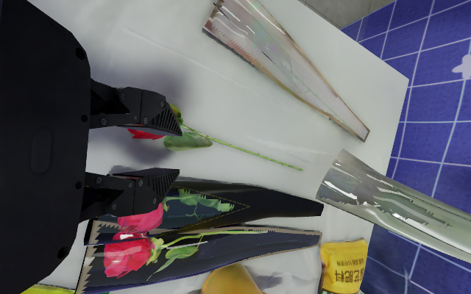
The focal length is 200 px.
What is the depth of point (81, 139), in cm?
7.1
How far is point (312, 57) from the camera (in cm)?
39.5
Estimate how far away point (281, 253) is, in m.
0.414
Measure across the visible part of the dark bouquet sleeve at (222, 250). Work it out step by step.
Real span ≈ 42.8 cm
Endpoints: (80, 271), (322, 236)
Span in pixels = √((322 - 80)² + (271 - 236)²) = 245 px
